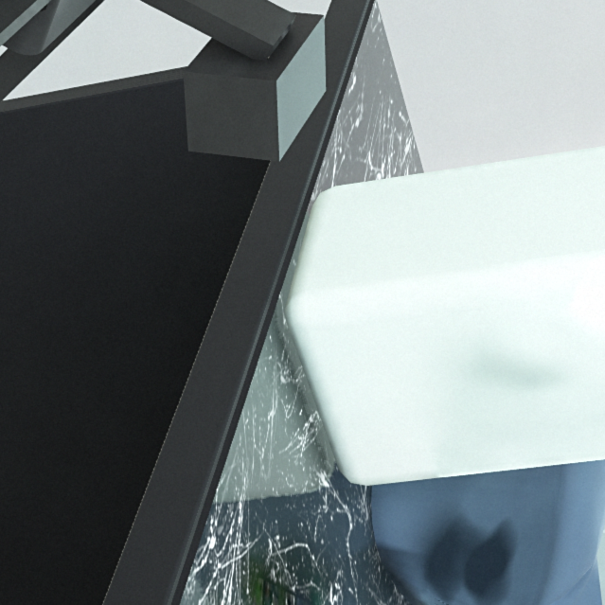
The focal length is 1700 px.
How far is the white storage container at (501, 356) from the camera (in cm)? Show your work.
True span ≈ 14.9 cm
Edges: (510, 160), (556, 464)
Span in the image = √((556 − 510)² + (464 − 160)²) = 307 px
Depth = focal length × true span ÷ span in the image = 1700 × 14.9 ÷ 307 = 82.5 cm
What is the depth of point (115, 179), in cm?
117.8
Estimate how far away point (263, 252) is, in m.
0.84
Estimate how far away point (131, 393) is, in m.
1.26
